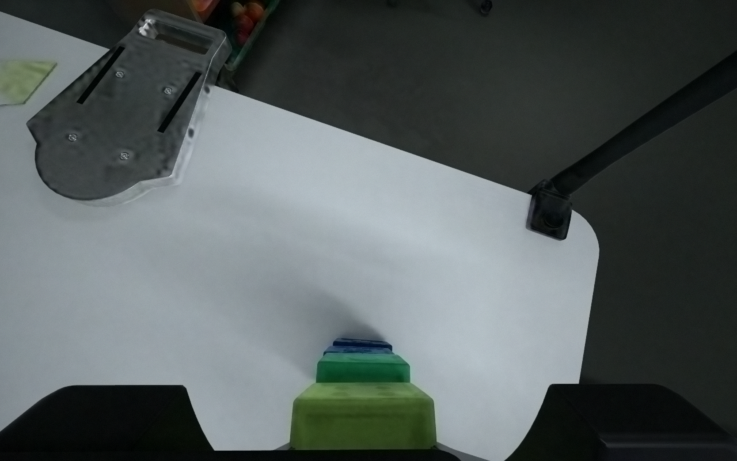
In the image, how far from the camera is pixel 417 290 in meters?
0.350

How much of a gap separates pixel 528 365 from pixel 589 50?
1681 millimetres

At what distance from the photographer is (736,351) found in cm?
106.2

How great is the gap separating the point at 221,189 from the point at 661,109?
43.6 cm

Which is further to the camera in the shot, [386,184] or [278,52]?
[278,52]

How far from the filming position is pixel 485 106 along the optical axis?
131.2 centimetres

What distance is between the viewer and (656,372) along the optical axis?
103.3 centimetres

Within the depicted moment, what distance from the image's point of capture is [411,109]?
1.295 m

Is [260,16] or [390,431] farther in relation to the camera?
[260,16]

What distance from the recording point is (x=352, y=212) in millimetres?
373

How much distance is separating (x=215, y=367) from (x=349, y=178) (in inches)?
10.06

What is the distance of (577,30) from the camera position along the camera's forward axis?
1452 mm

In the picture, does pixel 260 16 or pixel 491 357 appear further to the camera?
pixel 260 16

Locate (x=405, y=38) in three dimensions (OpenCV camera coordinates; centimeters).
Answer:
(16.8, -86.7, 140.2)

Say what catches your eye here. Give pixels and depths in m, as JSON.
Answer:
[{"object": "dark blue block", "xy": [359, 344], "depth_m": 0.280}, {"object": "grey plate", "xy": [145, 145], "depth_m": 0.365}, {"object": "thin yellow-green sheet", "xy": [22, 83], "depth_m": 0.406}]

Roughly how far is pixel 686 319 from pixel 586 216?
1.551 ft

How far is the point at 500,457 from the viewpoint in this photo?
30.6 cm

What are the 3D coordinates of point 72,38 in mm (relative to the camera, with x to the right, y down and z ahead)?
(-414, -268, 432)
